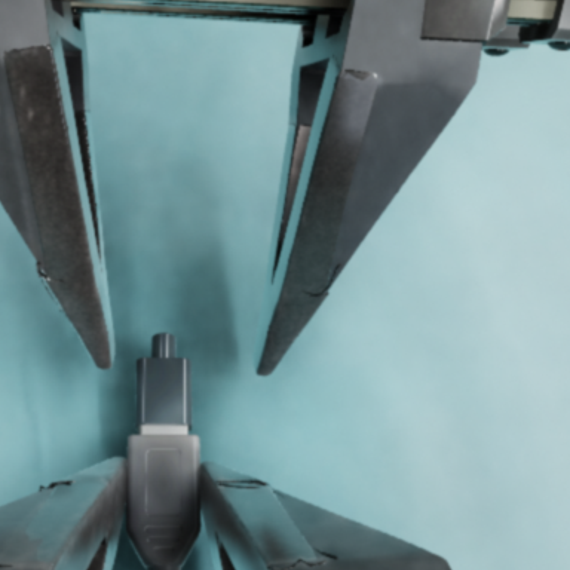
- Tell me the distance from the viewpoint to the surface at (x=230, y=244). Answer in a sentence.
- That's 8.2 inches.
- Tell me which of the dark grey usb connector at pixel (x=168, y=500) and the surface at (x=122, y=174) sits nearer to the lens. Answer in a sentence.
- That would be the dark grey usb connector at pixel (x=168, y=500).
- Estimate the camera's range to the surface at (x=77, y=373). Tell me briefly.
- 7.1 inches from the camera.
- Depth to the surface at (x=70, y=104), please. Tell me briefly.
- Maybe 5.3 inches.
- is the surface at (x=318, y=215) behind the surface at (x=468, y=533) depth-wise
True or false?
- False
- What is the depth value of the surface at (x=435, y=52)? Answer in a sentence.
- The depth is 5.2 inches.
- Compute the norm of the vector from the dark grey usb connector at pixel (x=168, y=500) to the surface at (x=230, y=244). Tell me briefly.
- Roughly 3.4 inches in a straight line.
